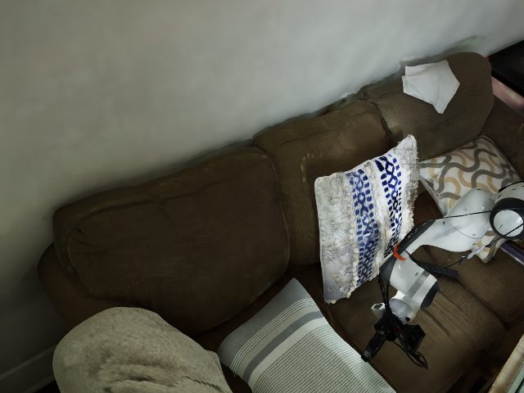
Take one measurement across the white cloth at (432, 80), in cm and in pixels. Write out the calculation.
Actual size ≈ 22.7 cm
Opposite edges: (408, 66), (455, 94)
Apparent size = √((455 − 408)² + (94 − 66)²) = 55 px
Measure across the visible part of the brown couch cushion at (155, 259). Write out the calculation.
Actual size ≈ 68.2 cm
Opposite edges: (76, 284), (285, 220)
Apparent size = √((285 − 76)² + (284 − 220)²) = 219 px
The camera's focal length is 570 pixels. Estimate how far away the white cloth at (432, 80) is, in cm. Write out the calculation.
Distance = focal length × actual size / apparent size = 570 × 22.7 / 55 = 235.3 cm
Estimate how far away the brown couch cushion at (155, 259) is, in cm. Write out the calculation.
Distance = focal length × actual size / apparent size = 570 × 68.2 / 219 = 177.5 cm
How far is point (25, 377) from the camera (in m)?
1.974
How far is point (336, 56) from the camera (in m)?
1.994
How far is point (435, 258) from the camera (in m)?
2.192
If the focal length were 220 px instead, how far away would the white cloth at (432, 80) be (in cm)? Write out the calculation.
Distance = focal length × actual size / apparent size = 220 × 22.7 / 55 = 90.8 cm
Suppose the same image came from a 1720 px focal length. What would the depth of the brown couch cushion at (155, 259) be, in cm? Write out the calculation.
Distance = focal length × actual size / apparent size = 1720 × 68.2 / 219 = 535.6 cm
